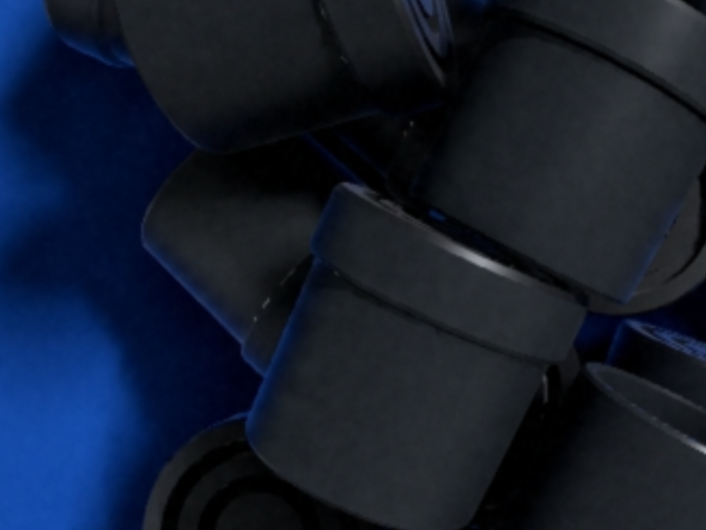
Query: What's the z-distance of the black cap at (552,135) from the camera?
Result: 3.6 inches
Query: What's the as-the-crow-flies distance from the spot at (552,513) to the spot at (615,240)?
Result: 1.2 inches
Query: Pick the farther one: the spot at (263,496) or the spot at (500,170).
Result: the spot at (263,496)
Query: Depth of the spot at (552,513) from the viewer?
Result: 3.9 inches
